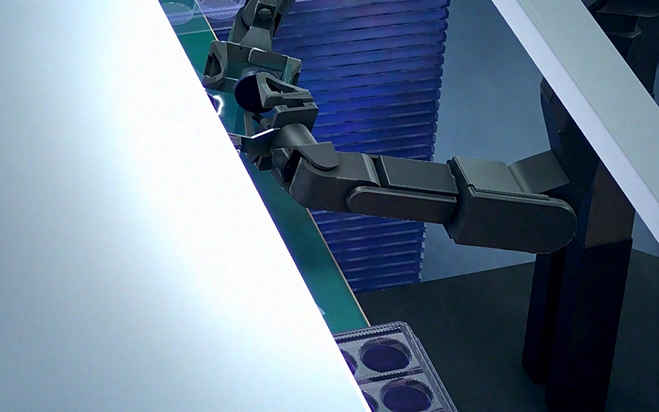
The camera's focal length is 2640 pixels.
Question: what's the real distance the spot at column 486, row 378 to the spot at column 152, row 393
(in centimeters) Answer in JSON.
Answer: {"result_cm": 156}

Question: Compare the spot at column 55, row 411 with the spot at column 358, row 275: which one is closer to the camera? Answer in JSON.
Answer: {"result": "spot at column 55, row 411"}

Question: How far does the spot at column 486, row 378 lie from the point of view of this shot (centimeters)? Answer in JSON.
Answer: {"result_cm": 416}

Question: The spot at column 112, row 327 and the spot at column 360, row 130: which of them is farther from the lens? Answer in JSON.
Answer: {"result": "spot at column 360, row 130"}

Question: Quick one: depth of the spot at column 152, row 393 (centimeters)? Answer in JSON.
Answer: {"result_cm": 267}

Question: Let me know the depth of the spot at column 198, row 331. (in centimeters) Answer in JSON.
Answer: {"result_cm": 274}

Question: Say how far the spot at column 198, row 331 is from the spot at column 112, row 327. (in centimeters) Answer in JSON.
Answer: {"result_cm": 9}

